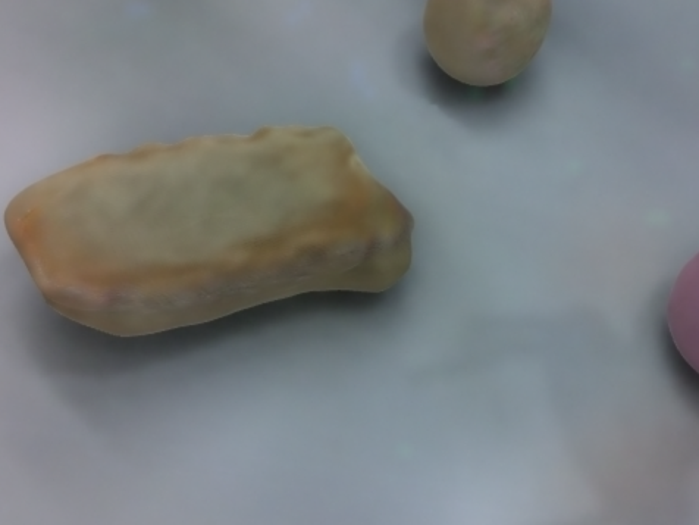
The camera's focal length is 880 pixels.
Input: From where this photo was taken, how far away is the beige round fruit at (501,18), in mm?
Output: approximately 386 millimetres
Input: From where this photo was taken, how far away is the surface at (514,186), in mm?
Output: approximately 398 millimetres
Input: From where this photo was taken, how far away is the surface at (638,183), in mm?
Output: approximately 412 millimetres
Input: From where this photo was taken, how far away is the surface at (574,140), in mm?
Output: approximately 418 millimetres
